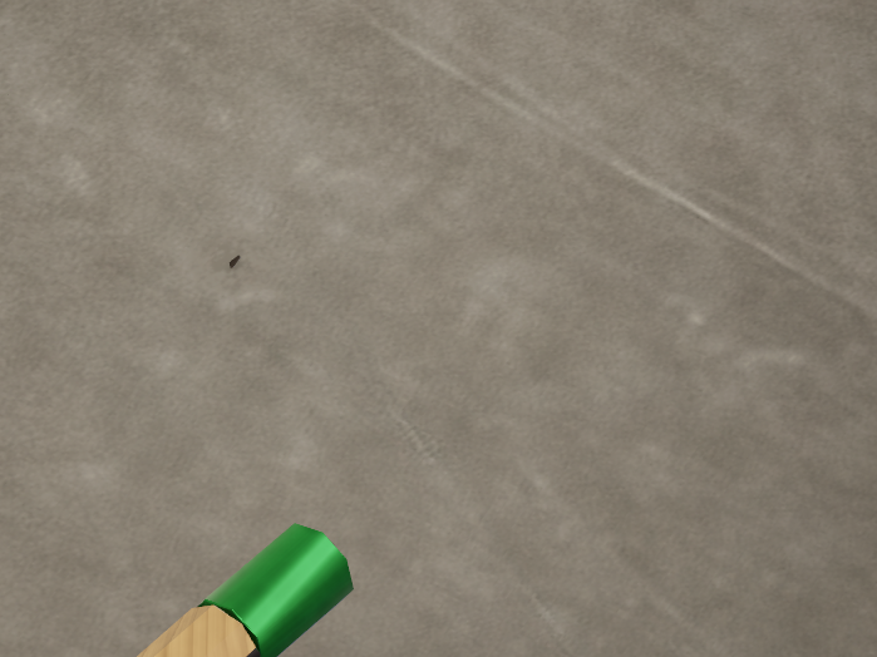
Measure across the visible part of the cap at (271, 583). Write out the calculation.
True span ≈ 1.5 cm
Endpoints: (251, 559), (310, 628)
Span in pixels = √((310 − 251)² + (628 − 559)²) = 91 px
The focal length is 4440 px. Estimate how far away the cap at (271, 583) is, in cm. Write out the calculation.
Depth = focal length × true span / span in pixels = 4440 × 1.5 / 91 = 73.2 cm
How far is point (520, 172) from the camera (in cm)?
108.7
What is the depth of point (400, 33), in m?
1.12
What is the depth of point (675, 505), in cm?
100.9
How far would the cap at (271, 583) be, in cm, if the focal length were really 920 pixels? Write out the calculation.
Depth = focal length × true span / span in pixels = 920 × 1.5 / 91 = 15.2 cm
